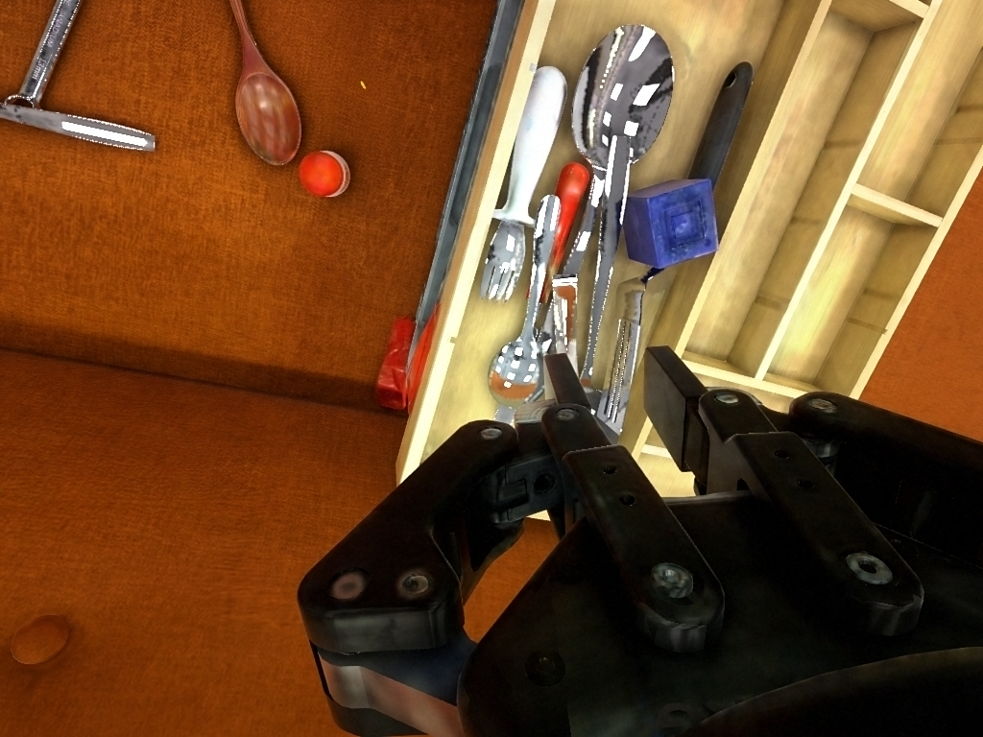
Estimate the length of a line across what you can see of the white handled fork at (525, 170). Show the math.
Real span ≈ 12.8 cm
Endpoints: (496, 291), (552, 66)
Span in pixels = √((552 - 496)² + (291 - 66)²) = 232 px
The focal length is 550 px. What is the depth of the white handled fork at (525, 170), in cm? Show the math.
Distance from the camera = focal length · real span / span in pixels = 550 · 12.8 / 232 = 30.3 cm
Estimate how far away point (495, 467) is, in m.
0.113
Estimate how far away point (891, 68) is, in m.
0.321
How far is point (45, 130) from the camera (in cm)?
37.4
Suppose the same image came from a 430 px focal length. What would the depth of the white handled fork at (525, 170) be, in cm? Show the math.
Distance from the camera = focal length · real span / span in pixels = 430 · 12.8 / 232 = 23.7 cm
